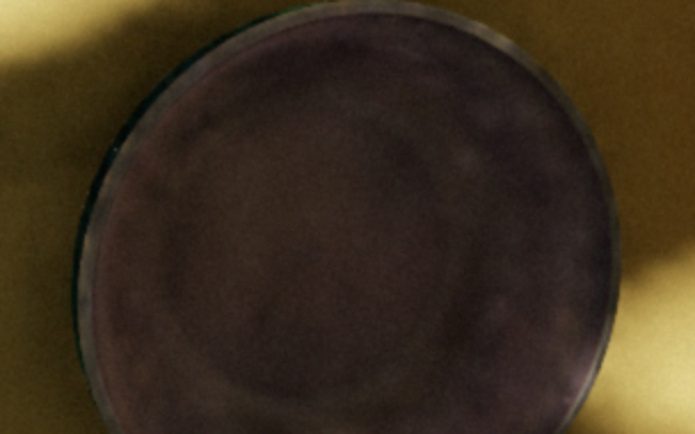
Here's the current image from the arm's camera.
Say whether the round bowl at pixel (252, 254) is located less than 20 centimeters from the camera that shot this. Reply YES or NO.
NO.
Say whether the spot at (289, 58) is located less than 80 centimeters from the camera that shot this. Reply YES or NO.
YES.
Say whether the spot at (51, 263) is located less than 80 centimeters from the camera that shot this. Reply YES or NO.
YES.
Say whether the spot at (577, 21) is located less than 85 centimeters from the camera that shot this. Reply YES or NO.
YES.
